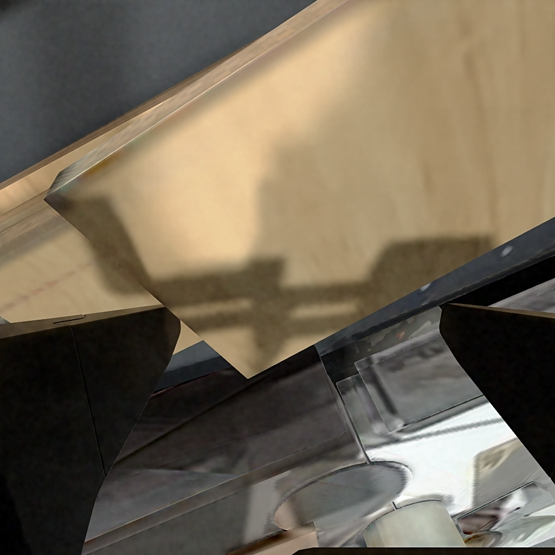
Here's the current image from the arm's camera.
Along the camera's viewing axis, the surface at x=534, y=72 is 0.09 m out.
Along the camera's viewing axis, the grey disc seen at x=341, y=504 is 0.33 m out.
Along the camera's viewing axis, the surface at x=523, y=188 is 0.11 m out.
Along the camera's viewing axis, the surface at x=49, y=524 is 0.06 m out.
